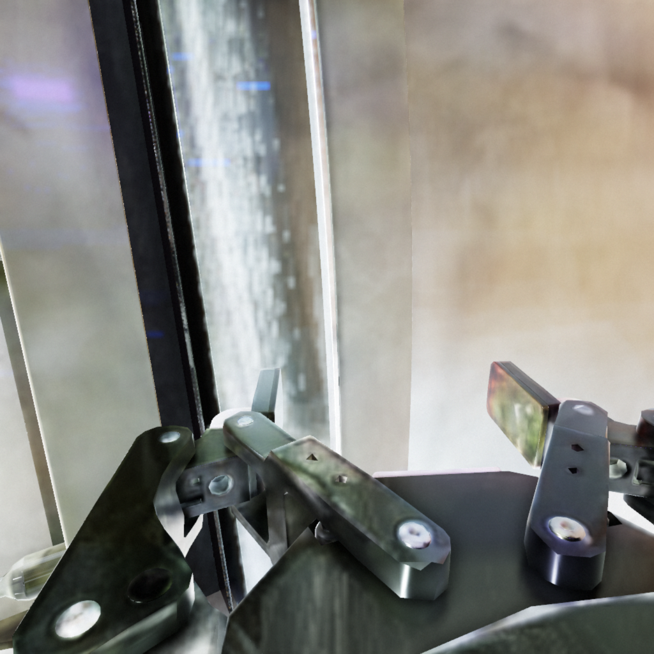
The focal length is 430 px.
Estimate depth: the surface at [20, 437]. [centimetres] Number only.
67.8
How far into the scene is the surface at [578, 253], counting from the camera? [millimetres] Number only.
302
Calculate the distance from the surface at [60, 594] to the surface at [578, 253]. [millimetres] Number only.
336
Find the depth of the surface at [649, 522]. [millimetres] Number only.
413
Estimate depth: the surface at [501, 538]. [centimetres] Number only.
7.6
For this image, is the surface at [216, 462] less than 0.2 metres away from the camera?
Yes.
